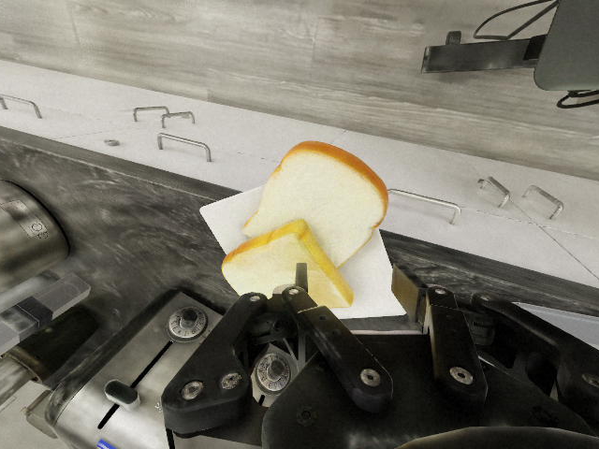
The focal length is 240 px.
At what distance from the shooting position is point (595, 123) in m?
0.753

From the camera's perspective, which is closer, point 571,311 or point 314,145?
point 314,145

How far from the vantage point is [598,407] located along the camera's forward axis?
0.062 metres

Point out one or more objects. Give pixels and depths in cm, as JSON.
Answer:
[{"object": "long grey block", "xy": [12, 332], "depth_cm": 39.4}, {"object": "cupboard door", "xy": [123, 108], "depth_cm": 67.8}]

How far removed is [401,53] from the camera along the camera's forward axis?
82.6 cm

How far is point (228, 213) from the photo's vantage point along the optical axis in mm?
265

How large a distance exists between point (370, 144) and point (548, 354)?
28.77 inches

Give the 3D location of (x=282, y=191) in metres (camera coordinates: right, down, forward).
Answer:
(-0.015, -0.029, 0.204)

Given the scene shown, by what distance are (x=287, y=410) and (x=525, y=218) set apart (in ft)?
1.657

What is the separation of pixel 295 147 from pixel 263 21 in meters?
1.036

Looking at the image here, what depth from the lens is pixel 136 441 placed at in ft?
0.794

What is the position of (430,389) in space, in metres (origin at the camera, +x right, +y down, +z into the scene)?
(0.037, 0.047, 0.067)

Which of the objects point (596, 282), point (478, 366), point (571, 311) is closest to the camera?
point (478, 366)

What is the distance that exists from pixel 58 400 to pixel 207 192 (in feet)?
0.858

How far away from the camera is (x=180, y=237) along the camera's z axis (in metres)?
0.333

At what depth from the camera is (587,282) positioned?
0.254m

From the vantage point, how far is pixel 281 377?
32.7 cm

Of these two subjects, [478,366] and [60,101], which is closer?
[478,366]
